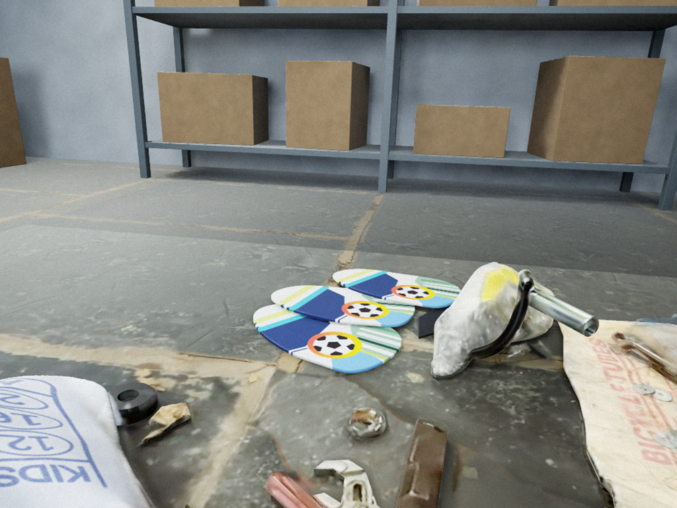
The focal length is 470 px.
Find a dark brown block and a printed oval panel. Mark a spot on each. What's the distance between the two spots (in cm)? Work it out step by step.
Dark brown block: pixel (420, 492), depth ≈ 44.0 cm
Printed oval panel: pixel (311, 299), depth ≈ 88.3 cm
Difference in the image plane ≈ 18.7 cm
Depth difference = 88.3 - 44.0 = 44.3 cm
Total distance = √(difference in the image plane² + depth difference²) = √(18.7² + 44.3²) = 48.1 cm
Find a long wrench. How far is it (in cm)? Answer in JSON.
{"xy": [616, 337], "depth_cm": 72.5}
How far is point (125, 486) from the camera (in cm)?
40.0
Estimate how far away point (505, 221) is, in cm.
157.8
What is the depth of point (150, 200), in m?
1.72
